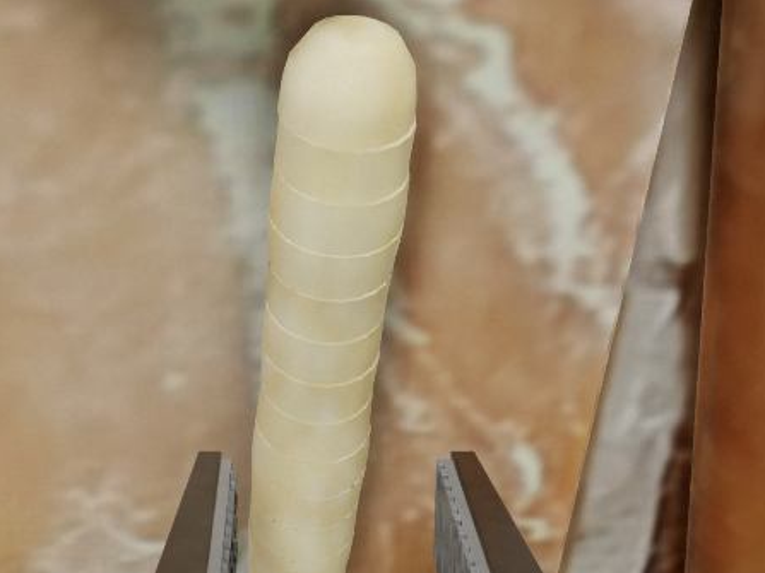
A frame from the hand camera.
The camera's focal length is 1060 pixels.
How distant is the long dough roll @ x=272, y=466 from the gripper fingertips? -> about 2.1cm
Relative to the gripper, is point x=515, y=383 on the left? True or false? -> false
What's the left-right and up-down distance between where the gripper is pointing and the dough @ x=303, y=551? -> left by 0.6cm, down by 2.3cm
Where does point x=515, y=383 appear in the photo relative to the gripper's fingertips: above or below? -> above
